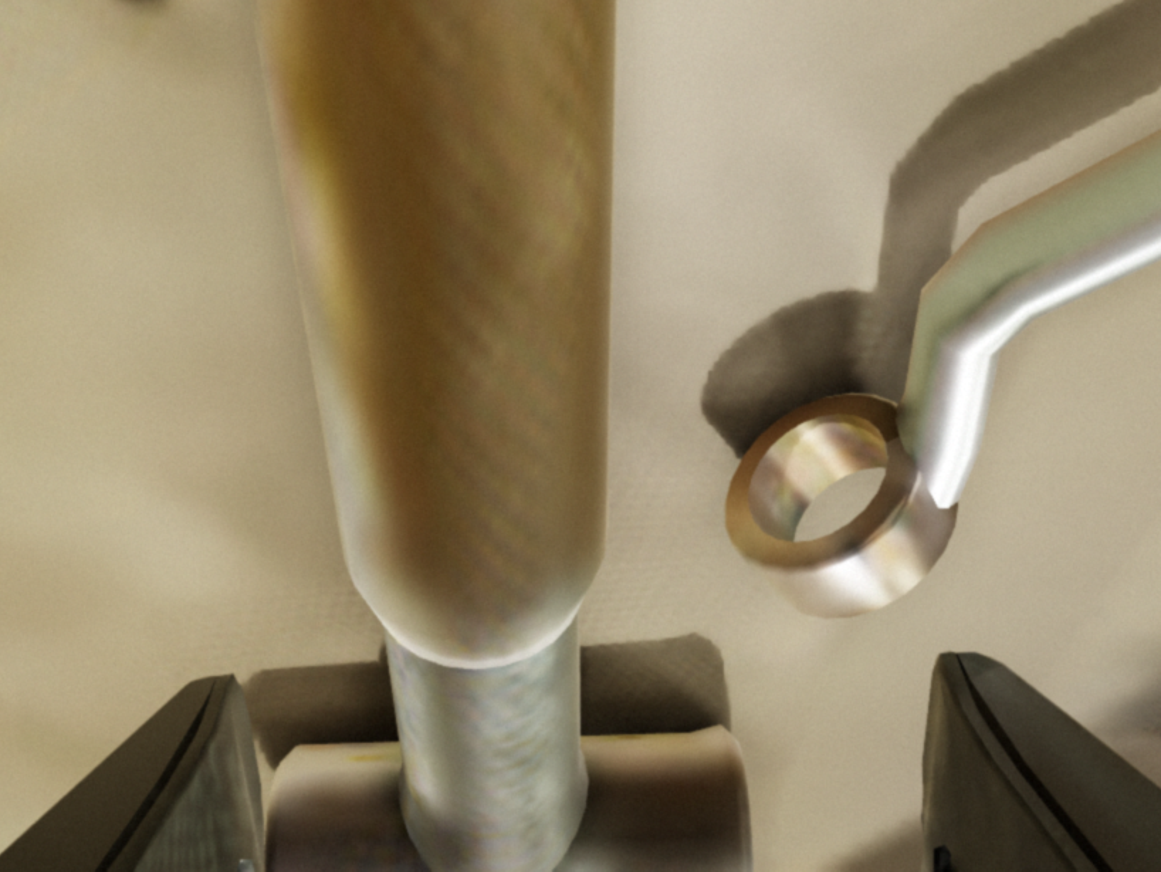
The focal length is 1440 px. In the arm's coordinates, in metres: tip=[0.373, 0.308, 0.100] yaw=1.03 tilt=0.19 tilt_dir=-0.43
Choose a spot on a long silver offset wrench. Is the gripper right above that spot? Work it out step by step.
Long silver offset wrench: pixel (917, 506)
Spot straight below the gripper: (555, 416)
Gap right in the picture ~ 0.034 m
Gap up in the picture ~ -0.020 m
Picture right, in the arm's axes = (cos(yaw), sin(yaw)) = (cos(1.03), sin(1.03)) = (0.515, 0.857)
Picture up, in the arm's axes = (-sin(yaw), cos(yaw)) = (-0.857, 0.515)
Move = gap right * picture right + gap up * picture up = 0.034 * (0.515, 0.857) + (-0.020) * (-0.857, 0.515) = (0.035, 0.019) m
New position = tip + move = (0.373, 0.308) + (0.035, 0.019) = (0.408, 0.327) m
Length of the move = sqrt(0.035**2 + 0.019**2) = 0.040 m
Lined up (within 0.02 m)? 0.040 >= 0.02, so no
